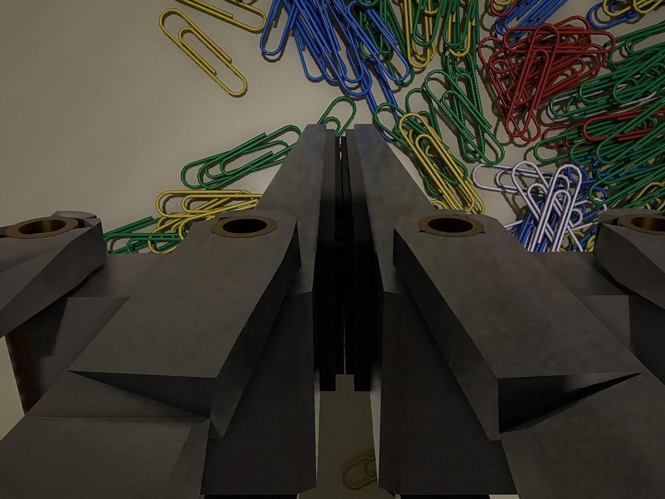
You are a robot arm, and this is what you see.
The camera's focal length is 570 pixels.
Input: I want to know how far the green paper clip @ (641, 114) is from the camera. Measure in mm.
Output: Roughly 152 mm.
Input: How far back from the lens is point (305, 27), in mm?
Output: Approximately 161 mm.
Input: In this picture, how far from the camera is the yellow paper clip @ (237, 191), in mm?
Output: Close to 157 mm.
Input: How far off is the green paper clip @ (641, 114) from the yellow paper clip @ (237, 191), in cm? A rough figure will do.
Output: 11 cm
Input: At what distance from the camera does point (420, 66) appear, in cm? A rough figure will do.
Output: 16 cm or so.
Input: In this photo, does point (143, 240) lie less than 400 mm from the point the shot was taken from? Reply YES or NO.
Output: YES
